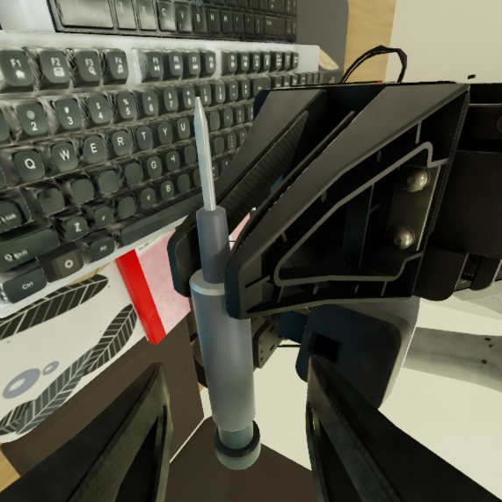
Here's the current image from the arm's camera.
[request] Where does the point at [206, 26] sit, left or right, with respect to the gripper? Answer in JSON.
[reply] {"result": "left"}
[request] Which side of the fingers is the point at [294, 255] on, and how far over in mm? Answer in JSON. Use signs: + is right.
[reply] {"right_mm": 22}
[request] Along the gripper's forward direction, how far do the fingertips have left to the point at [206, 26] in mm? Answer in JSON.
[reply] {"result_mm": 248}
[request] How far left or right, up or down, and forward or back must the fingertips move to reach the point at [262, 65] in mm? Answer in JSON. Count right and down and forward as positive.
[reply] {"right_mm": 27, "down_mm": -94, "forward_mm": 283}
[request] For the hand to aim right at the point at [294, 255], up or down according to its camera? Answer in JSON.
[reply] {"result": "up"}
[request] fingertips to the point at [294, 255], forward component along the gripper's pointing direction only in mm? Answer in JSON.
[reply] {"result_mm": 41}
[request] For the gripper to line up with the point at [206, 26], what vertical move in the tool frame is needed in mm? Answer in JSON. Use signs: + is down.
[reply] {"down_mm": -117}
